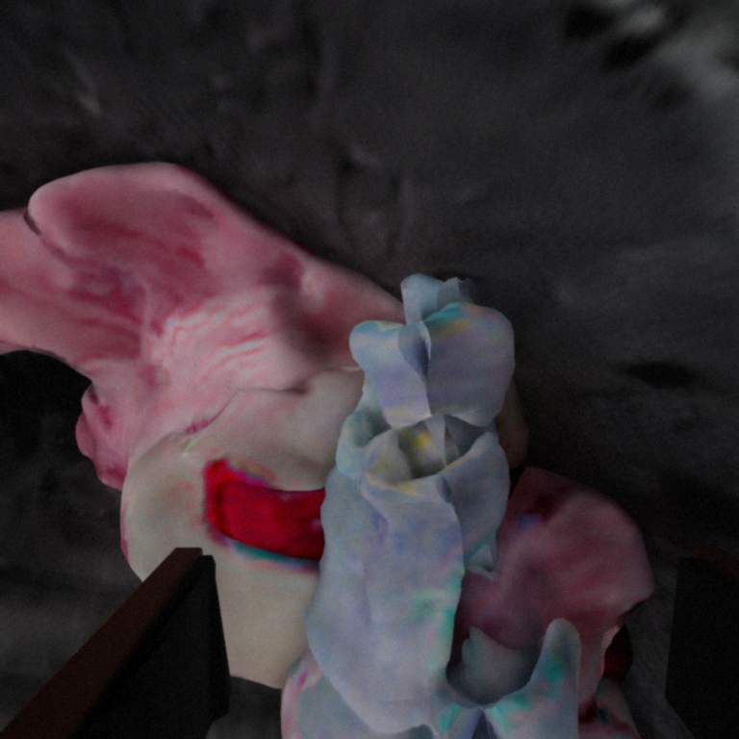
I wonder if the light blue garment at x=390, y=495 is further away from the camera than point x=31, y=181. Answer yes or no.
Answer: No.
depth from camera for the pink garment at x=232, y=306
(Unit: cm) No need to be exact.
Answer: The camera is 14 cm from the pink garment at x=232, y=306.
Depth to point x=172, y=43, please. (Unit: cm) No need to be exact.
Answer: It's 9 cm away.
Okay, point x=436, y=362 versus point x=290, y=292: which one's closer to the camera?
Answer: Point x=436, y=362 is closer.
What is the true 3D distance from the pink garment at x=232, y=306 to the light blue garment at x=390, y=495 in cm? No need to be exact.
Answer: 8 cm or so.
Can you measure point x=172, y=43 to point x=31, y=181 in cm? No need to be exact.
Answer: 8 cm
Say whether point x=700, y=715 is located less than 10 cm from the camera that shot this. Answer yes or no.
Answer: Yes.
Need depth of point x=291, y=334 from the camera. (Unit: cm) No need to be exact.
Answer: That's 14 cm.
